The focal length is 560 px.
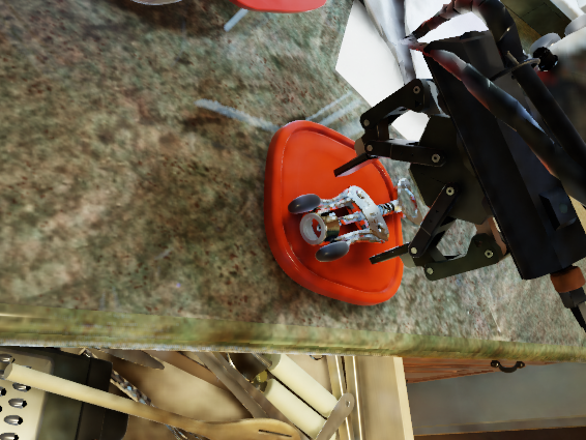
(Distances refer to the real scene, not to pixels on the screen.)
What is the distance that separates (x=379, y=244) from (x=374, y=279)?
0.04m

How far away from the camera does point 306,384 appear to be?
1.987 feet

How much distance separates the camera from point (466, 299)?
61.5cm

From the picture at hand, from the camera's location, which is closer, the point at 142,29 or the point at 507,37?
the point at 507,37

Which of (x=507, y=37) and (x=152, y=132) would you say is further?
(x=152, y=132)

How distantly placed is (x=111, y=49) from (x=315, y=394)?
409 millimetres

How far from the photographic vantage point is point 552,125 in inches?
10.27

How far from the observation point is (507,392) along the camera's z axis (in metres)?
1.16

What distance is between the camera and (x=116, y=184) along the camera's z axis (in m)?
0.37

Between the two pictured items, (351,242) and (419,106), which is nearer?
(419,106)

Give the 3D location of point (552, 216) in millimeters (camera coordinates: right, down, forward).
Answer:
(128, -2, 279)

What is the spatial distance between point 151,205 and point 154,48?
0.13 metres

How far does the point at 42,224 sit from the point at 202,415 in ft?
0.94

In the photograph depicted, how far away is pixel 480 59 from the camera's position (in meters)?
0.29

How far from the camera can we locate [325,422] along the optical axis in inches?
23.71

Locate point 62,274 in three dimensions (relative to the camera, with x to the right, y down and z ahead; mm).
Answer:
(-134, 32, 324)

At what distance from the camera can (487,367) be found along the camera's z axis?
1020mm
